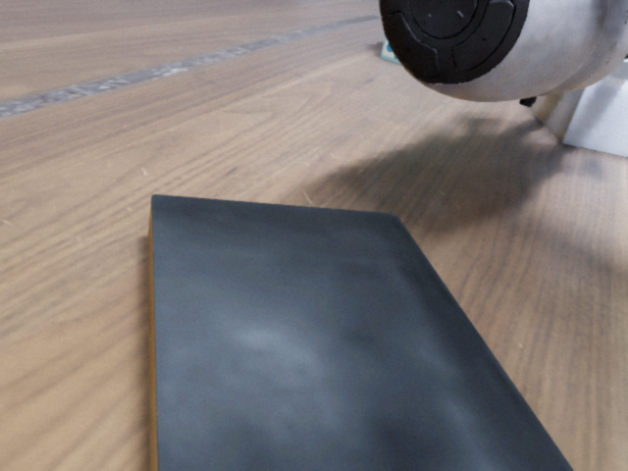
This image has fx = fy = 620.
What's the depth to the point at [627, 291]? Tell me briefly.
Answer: Somewhere near 12.8 inches.
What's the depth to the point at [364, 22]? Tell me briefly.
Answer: Somewhere near 35.0 inches.
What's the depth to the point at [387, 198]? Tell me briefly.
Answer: Somewhere near 14.3 inches.
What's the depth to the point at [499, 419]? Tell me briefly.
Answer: Somewhere near 7.3 inches.
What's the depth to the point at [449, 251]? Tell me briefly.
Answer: Somewhere near 12.7 inches.
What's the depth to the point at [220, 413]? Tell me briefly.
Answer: Somewhere near 6.5 inches.
